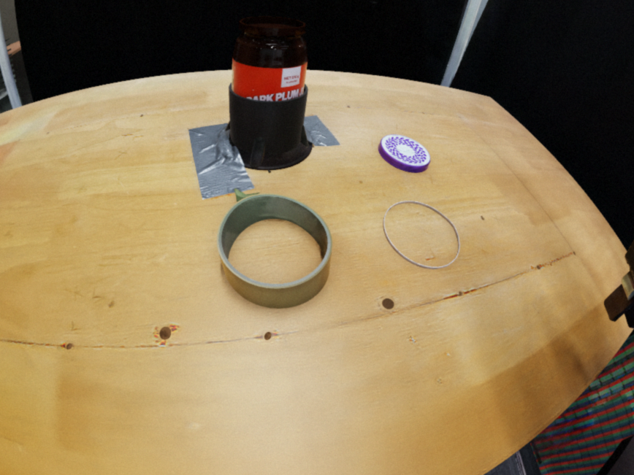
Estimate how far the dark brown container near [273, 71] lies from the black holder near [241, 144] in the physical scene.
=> 8.6 centimeters
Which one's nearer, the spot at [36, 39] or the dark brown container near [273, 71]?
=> the dark brown container near [273, 71]
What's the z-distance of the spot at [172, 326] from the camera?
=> 17.5 centimeters
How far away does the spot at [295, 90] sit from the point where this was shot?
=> 24.5 centimeters
